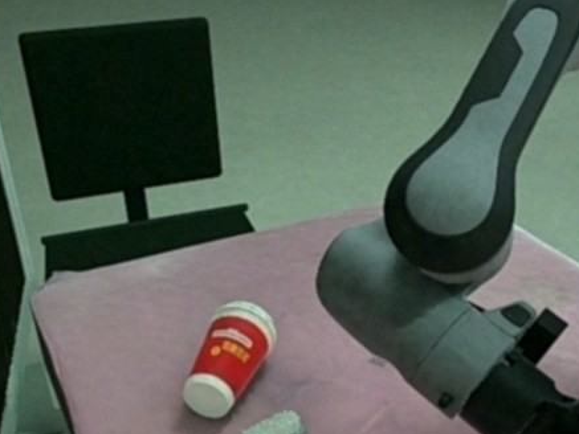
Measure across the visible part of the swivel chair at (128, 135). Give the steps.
True size ≈ 39.5 cm
Edges: (42, 155), (216, 116)
Size in pixels = √((216 − 42)² + (155 − 116)²) = 178 px
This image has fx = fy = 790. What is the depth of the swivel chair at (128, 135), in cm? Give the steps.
Distance from the camera = focal length × true size / size in pixels = 790 × 39.5 / 178 = 175.3 cm
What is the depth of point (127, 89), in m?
1.747
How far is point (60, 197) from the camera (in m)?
1.805
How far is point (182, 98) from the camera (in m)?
1.801
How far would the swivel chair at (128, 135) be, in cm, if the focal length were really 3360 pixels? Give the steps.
Distance from the camera = focal length × true size / size in pixels = 3360 × 39.5 / 178 = 745.6 cm
